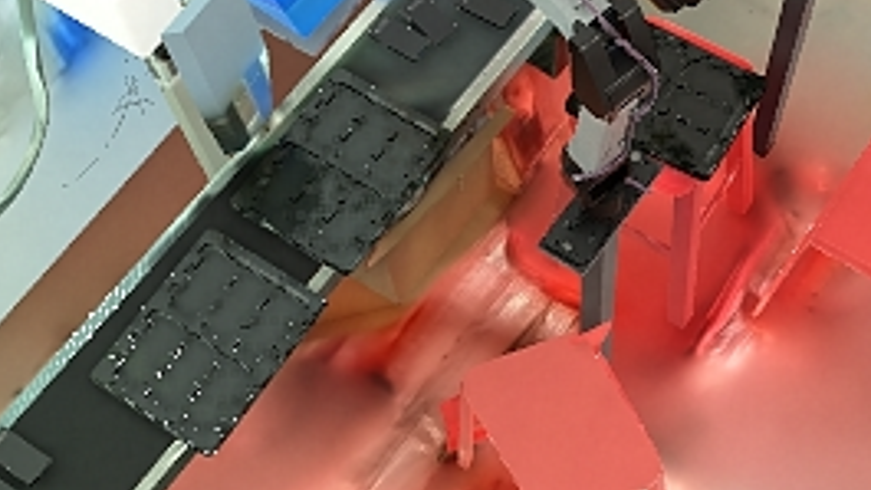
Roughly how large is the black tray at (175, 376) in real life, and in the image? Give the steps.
Real span ≈ 27.6 cm
Edge pixels: (148, 420), (267, 263)
Span in pixels = √((267 − 148)² + (420 − 263)²) = 197 px
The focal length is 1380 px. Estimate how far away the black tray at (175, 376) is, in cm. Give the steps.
Distance = focal length × real span / span in pixels = 1380 × 27.6 / 197 = 193.3 cm
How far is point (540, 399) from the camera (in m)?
2.121
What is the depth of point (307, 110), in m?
2.071
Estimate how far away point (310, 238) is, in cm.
199.3
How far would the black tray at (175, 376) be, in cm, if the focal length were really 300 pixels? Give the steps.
Distance = focal length × real span / span in pixels = 300 × 27.6 / 197 = 42.0 cm
